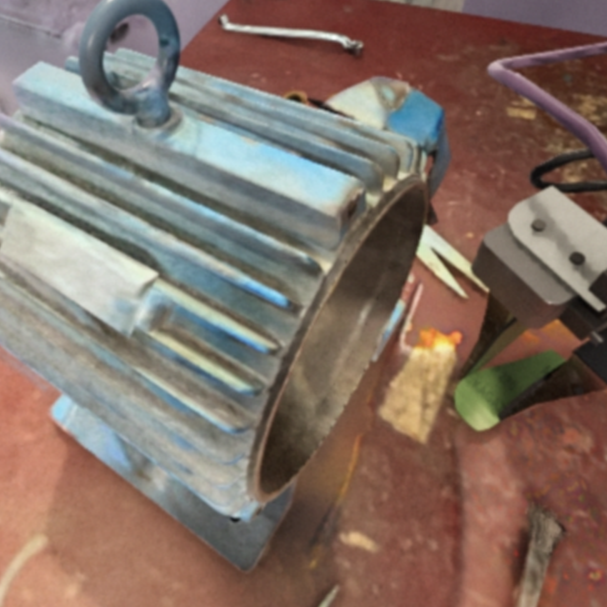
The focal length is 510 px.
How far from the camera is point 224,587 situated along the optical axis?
1.068ft

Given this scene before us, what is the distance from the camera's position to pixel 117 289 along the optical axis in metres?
0.186

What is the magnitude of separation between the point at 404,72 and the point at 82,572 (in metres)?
0.568

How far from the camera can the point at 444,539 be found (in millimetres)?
341

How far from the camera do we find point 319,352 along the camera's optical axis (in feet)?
1.134

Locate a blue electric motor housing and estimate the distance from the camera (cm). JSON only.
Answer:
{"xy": [147, 302], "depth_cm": 18.4}

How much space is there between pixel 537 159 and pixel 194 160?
418mm

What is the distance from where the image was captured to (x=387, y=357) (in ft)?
1.323

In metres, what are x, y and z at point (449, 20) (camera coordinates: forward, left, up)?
(0.638, -0.178, 0.355)

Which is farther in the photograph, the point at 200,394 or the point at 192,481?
the point at 192,481

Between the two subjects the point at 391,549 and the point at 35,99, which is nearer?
the point at 35,99

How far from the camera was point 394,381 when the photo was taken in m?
0.394

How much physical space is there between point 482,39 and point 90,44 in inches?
23.03

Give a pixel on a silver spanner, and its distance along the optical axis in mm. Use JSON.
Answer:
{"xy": [356, 49], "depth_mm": 599}

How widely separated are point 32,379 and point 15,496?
0.289 ft

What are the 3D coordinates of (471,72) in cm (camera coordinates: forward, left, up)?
(58.1, -18.3, 26.1)

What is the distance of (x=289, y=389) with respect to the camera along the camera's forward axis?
0.335 metres

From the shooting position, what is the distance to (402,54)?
1.988 ft

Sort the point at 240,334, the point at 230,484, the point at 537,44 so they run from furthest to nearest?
the point at 537,44
the point at 230,484
the point at 240,334
